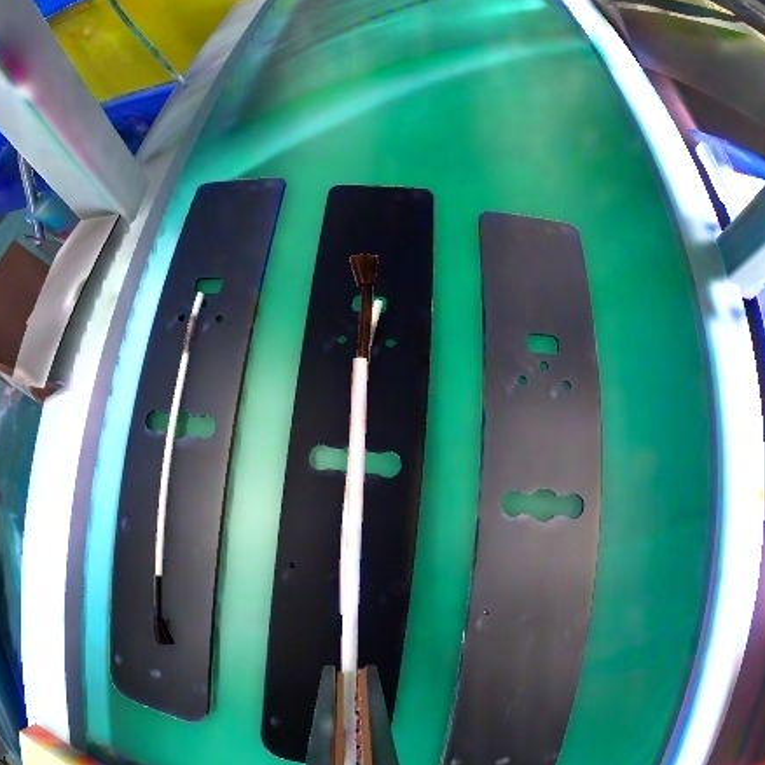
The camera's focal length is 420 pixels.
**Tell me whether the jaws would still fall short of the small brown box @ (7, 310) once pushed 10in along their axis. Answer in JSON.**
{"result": false}

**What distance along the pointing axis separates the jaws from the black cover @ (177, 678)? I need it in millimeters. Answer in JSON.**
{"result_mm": 79}

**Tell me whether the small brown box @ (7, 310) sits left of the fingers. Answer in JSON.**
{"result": true}

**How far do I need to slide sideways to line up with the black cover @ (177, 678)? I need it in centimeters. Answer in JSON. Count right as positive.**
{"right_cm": -10.1}

